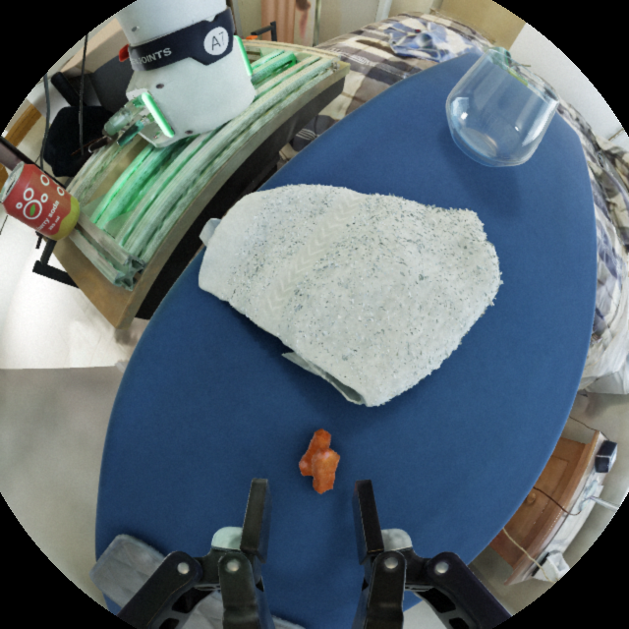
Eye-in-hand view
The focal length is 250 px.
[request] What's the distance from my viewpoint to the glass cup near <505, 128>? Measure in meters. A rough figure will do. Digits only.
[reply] 0.11
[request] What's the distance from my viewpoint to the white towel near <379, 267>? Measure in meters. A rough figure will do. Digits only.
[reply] 0.10
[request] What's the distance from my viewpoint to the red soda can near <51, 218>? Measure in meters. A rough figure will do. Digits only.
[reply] 0.16
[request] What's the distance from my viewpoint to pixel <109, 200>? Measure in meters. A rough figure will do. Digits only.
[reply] 0.21
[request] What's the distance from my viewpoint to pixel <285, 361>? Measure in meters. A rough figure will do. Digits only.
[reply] 0.14
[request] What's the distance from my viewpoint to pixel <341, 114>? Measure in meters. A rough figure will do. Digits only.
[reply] 0.49
